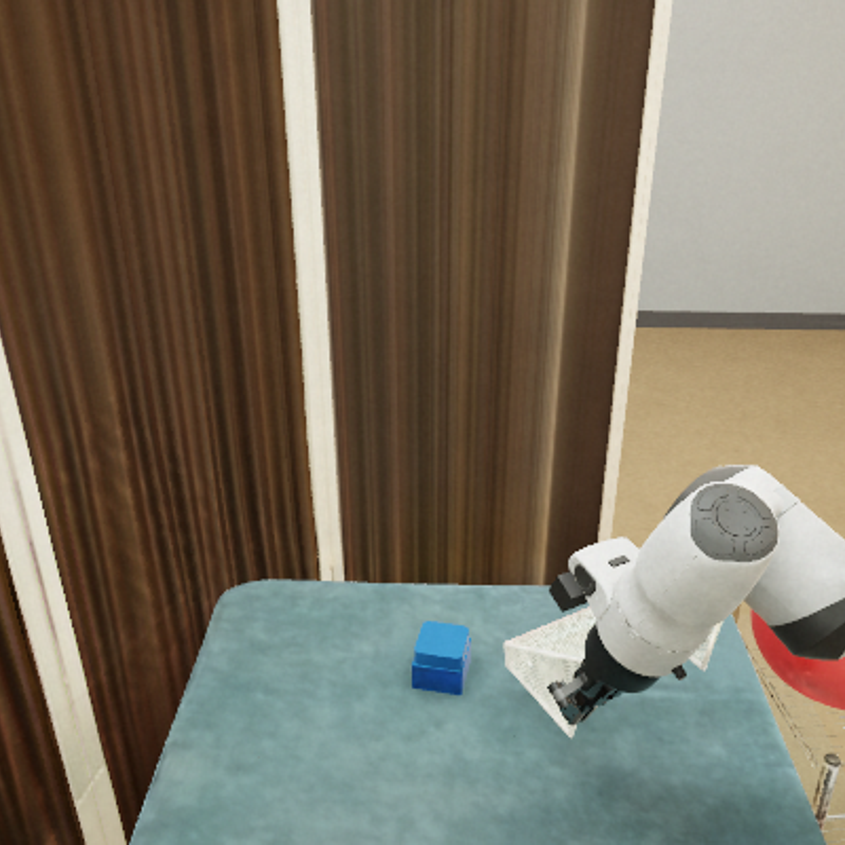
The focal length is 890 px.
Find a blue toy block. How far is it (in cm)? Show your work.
Position in the image: (446, 645)
Opposite edges: (437, 692), (447, 623)
Size in the image = sqrt((447 - 437)**2 + (692 - 623)**2) = 70 px
Real size ~ 8.3 cm
Depth = focal length * real size / size in the image = 890 * 8.3 / 70 = 105.5 cm
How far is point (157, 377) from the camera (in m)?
1.14
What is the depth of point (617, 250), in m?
1.45
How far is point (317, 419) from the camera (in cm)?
140.8
